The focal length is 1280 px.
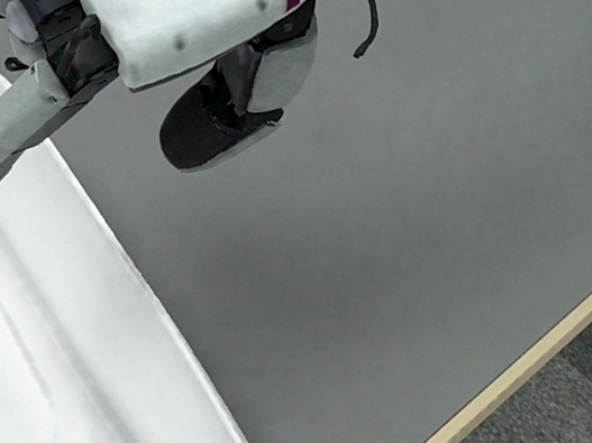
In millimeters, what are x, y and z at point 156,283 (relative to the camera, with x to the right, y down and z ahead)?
(-70, 31, 644)

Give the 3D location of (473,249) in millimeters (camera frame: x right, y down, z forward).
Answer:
(95, 15, 698)

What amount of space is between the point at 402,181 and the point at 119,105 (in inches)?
6.34

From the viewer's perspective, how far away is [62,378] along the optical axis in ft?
1.969

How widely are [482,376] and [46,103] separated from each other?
1.063 ft

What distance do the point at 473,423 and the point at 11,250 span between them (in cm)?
25.0

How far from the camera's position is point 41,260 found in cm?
60.3

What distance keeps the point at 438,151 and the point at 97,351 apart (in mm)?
247

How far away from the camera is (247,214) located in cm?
68.0

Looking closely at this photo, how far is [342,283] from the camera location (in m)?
0.667

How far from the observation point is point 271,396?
62.1cm

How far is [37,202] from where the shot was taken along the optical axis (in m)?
0.585

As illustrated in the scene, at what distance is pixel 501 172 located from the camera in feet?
2.403

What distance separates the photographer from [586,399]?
1599 millimetres

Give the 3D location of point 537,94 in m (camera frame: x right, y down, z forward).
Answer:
(0.142, -0.074, 0.772)

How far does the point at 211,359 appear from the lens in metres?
0.626

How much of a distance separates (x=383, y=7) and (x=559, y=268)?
0.198 metres
